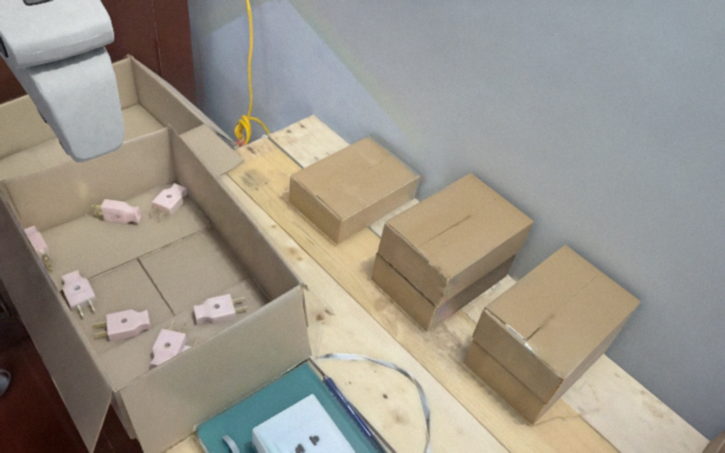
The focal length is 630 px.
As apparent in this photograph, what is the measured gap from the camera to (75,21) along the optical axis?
1.270 feet

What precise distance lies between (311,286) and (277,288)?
7.0 cm

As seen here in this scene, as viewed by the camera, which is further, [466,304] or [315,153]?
[315,153]

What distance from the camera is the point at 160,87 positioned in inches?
39.09

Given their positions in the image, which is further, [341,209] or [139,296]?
[341,209]

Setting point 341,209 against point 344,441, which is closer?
point 344,441

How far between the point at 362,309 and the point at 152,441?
0.894 feet

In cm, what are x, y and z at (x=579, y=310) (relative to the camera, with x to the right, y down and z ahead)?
(22.3, 8.6, 65.1)

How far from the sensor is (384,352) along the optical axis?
2.339 ft

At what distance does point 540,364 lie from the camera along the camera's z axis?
23.99 inches

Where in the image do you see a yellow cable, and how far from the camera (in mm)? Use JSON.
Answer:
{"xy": [238, 132], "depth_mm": 1049}

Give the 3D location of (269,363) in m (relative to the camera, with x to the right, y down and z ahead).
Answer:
(-0.095, 0.141, 0.649)

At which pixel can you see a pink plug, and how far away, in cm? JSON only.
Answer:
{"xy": [123, 329], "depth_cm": 67.3}

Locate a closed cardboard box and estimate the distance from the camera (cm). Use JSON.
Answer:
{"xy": [358, 201], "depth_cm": 80.3}

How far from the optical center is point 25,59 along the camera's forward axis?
378mm

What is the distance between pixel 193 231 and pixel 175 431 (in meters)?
0.269

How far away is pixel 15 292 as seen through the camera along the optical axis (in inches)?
26.72

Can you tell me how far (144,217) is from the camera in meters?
0.797

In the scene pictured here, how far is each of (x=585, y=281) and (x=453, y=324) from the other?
160mm

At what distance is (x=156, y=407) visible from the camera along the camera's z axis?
0.578 meters
